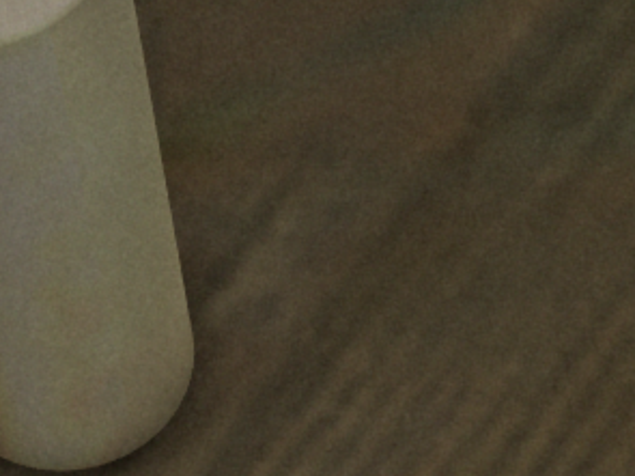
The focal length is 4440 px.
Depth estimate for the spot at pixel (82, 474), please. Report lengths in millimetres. 511 mm
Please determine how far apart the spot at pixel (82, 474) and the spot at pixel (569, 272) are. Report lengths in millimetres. 62 mm
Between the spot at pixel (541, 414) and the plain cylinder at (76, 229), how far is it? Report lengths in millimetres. 71 mm
